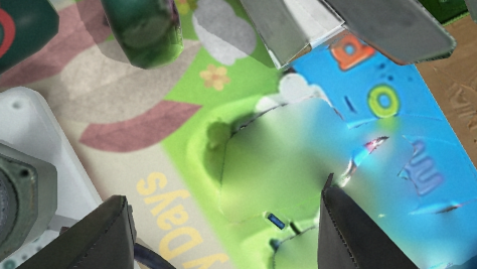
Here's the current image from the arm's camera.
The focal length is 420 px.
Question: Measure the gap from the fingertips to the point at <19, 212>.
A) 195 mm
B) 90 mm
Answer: B

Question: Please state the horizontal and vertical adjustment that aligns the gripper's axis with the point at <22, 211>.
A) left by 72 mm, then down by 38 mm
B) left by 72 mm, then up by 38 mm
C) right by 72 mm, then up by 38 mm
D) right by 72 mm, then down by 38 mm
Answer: A

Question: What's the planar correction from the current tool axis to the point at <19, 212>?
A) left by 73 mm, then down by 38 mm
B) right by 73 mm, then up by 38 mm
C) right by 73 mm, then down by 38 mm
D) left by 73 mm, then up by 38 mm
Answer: A

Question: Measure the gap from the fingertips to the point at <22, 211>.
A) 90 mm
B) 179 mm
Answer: A

